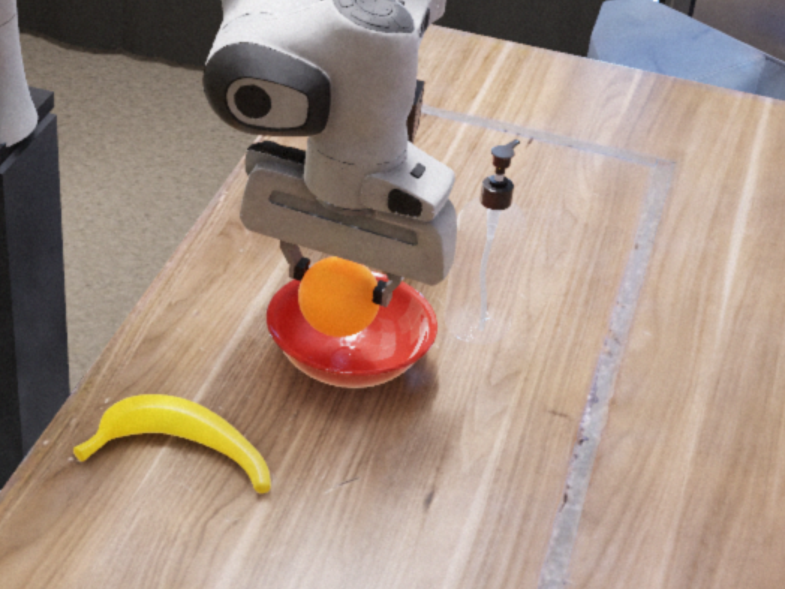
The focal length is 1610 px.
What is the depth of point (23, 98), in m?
1.817
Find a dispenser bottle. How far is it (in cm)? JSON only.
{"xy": [484, 297], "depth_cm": 156.8}
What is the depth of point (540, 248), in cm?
175.4
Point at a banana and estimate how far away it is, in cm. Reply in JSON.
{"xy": [189, 426], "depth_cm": 145.0}
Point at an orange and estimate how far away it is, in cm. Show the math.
Location: (345, 284)
Edges: (298, 296), (372, 296)
Apparent span = 372 - 298 = 74 px
True span ≈ 7.0 cm
Distance = focal length * true span / apparent span = 1610 * 7.0 / 74 = 152.3 cm
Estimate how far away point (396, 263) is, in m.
1.456
